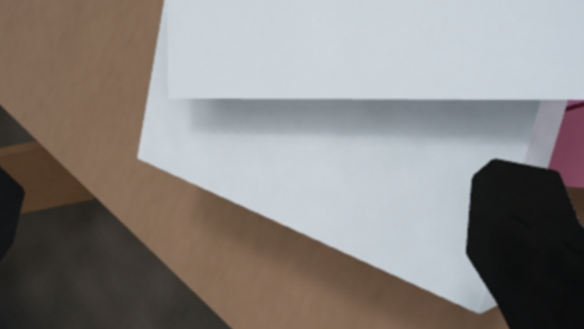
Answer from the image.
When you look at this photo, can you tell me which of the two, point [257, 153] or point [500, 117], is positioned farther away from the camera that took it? Point [257, 153].
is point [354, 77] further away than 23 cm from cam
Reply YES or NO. NO.
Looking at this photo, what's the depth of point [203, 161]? Approx. 21.2 cm.
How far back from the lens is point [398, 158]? Approx. 17.9 cm.
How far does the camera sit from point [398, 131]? Approx. 17.8 cm.
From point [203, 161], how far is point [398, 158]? Approx. 5.7 cm.
